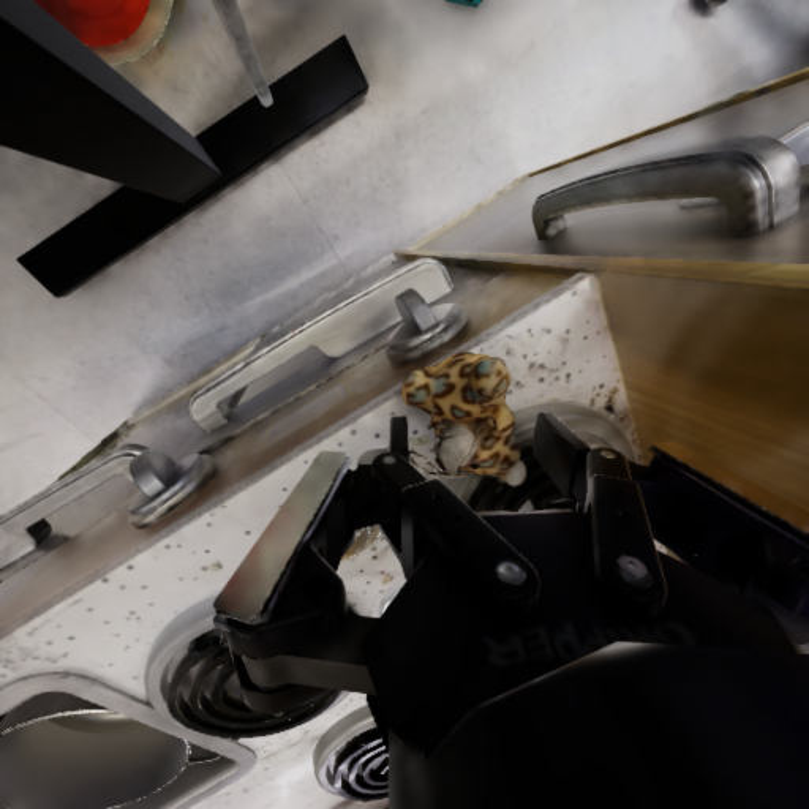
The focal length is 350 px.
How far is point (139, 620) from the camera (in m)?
0.198
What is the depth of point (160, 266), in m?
0.610
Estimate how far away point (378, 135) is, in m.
0.597
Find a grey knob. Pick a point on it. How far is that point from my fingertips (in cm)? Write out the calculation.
Where the fingertips would meet: pixel (469, 427), depth ≈ 17.1 cm
Grey knob: pixel (157, 476), depth ≈ 20.6 cm
Forward = object depth - fingertip depth = 20.6 - 17.1 = 3.5 cm
Right of the fingertips ≈ -17.6 cm
Down from the fingertips ≈ 3.1 cm
Distance = √(forward² + right² + down²) = √(3.5² + (-17.6)² + 3.1²) = 18.2 cm
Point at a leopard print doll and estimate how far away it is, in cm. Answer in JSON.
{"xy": [468, 384], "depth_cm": 14.8}
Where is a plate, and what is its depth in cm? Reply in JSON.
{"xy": [147, 27], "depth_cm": 46.3}
